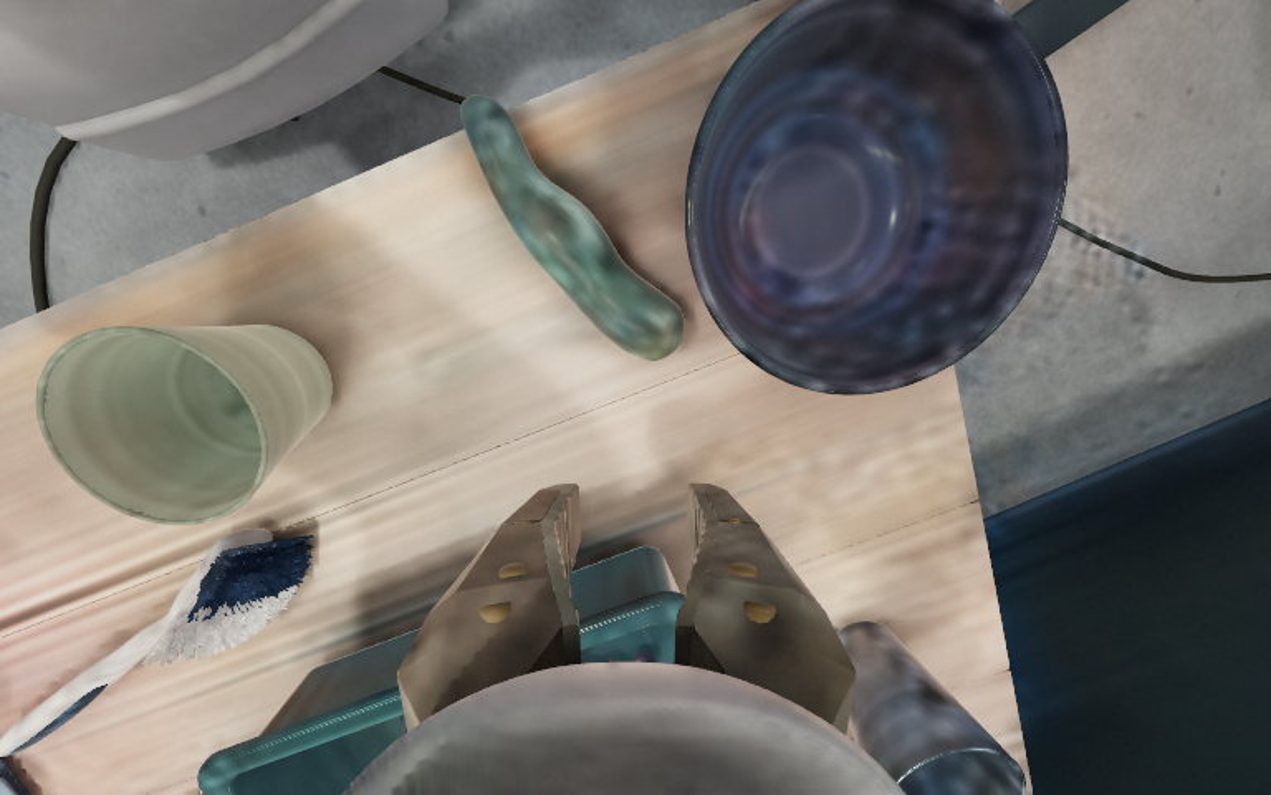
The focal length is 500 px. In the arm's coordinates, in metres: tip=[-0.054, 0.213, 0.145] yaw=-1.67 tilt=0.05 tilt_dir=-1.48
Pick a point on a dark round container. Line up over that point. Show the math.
Dark round container: at (911, 164)
Where the gripper would land: (623, 417)
Gap right in the picture ≈ 0.136 m
Gap up in the picture ≈ 0.132 m
Picture right, in the arm's axes = (cos(yaw), sin(yaw)) = (cos(-1.67), sin(-1.67)) = (-0.099, -0.995)
Picture up, in the arm's axes = (-sin(yaw), cos(yaw)) = (0.995, -0.099)
Move = gap right * picture right + gap up * picture up = 0.136 * (-0.099, -0.995) + 0.132 * (0.995, -0.099) = (0.118, -0.148) m
Goal = tip + move = (-0.054, 0.213) + (0.118, -0.148) = (0.064, 0.065) m
Length of the move = sqrt(0.118^2 + (-0.148)^2) = 0.189 m
Lined up to begin with (within 0.02 m)? 0.189 >= 0.02, so no
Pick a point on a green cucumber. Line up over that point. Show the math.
Green cucumber: at (651, 337)
Where the gripper would land: (623, 417)
Gap right in the picture ≈ 0.013 m
Gap up in the picture ≈ 0.054 m
Picture right, in the arm's axes = (cos(yaw), sin(yaw)) = (cos(-1.67), sin(-1.67)) = (-0.099, -0.995)
Picture up, in the arm's axes = (-sin(yaw), cos(yaw)) = (0.995, -0.099)
Move = gap right * picture right + gap up * picture up = 0.013 * (-0.099, -0.995) + 0.054 * (0.995, -0.099) = (0.052, -0.018) m
Goal = tip + move = (-0.054, 0.213) + (0.052, -0.018) = (-0.002, 0.195) m
Length of the move = sqrt(0.052^2 + (-0.018)^2) = 0.055 m
Lined up to begin with (within 0.02 m)? 0.055 >= 0.02, so no
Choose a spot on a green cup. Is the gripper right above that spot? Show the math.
Green cup: at (204, 396)
Where the gripper would land: (623, 417)
Gap right in the picture ≈ -0.216 m
Gap up in the picture ≈ 0.019 m
Picture right, in the arm's axes = (cos(yaw), sin(yaw)) = (cos(-1.67), sin(-1.67)) = (-0.099, -0.995)
Picture up, in the arm's axes = (-sin(yaw), cos(yaw)) = (0.995, -0.099)
Move = gap right * picture right + gap up * picture up = -0.216 * (-0.099, -0.995) + 0.019 * (0.995, -0.099) = (0.040, 0.213) m
Goal = tip + move = (-0.054, 0.213) + (0.040, 0.213) = (-0.014, 0.426) m
Length of the move = sqrt(0.040^2 + 0.213^2) = 0.217 m
Lined up (within 0.02 m)? 0.217 >= 0.02, so no
